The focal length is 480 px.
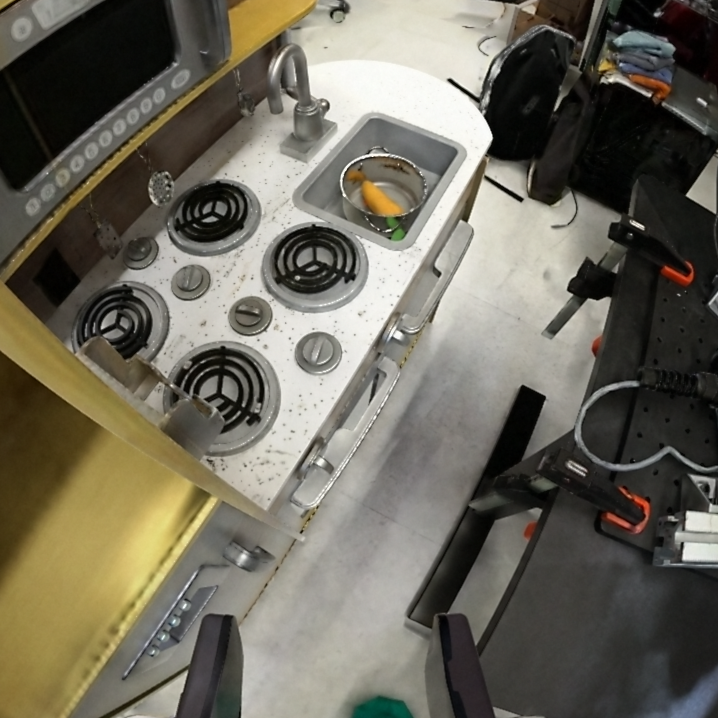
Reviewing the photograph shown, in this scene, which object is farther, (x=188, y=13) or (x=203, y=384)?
(x=203, y=384)

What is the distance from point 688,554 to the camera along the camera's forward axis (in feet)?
0.924

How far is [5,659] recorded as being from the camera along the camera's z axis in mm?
235

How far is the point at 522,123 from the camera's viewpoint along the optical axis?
1310mm

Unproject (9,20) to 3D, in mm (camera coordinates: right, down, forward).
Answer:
(-217, -204, 187)

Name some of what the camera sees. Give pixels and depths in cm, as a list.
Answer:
- backpack (519, 80): 123.5 cm
- dark bag (548, 184): 134.3 cm
- microwave door (45, 72): 24.4 cm

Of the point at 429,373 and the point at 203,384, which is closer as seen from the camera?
the point at 203,384

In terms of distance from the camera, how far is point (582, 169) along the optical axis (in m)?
1.384

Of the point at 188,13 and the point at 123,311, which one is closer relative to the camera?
the point at 188,13

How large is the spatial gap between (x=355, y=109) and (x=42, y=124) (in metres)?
0.573

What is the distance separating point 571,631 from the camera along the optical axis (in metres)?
0.308

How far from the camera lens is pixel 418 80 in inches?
30.50

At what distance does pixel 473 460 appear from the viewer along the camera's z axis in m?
1.075

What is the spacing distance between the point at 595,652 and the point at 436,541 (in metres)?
0.718

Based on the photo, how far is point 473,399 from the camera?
3.724 ft

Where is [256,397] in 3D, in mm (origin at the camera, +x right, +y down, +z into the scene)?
(-111, 43, 515)

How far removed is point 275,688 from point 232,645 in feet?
3.317

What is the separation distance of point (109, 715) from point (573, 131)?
1.572 meters
